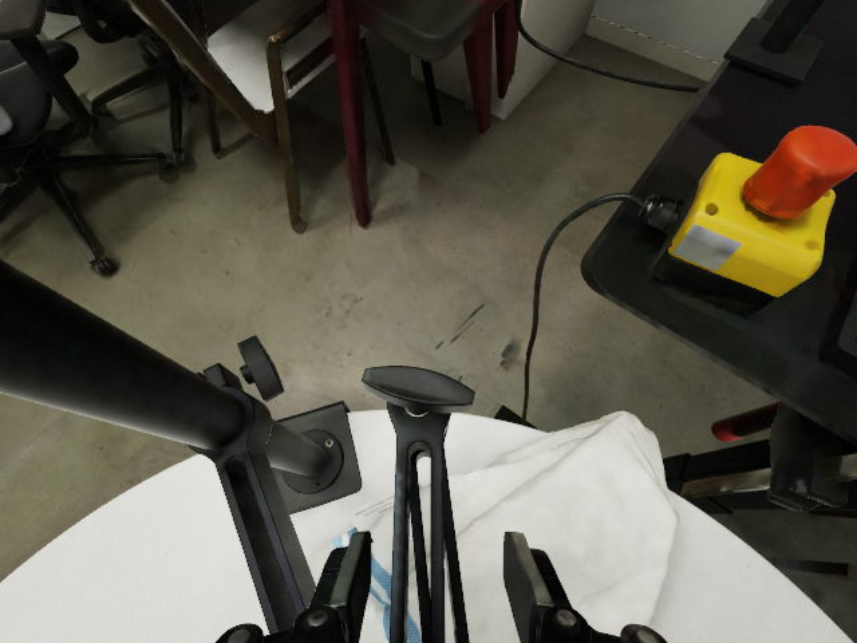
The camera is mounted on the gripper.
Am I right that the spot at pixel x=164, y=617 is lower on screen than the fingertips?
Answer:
yes
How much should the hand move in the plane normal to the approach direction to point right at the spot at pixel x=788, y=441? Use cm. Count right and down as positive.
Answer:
(27.1, 1.5)
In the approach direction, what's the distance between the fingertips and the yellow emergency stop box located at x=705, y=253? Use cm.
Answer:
11.7
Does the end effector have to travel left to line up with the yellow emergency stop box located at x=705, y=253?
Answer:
no
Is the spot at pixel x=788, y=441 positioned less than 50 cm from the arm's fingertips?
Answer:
yes
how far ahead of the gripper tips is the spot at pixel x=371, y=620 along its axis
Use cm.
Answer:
11.9
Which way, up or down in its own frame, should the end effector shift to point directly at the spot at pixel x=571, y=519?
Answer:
down
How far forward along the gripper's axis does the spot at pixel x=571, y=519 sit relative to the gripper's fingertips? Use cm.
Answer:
14.8
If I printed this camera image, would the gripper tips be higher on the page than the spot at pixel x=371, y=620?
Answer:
yes
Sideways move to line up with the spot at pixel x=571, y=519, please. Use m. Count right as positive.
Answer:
0.107
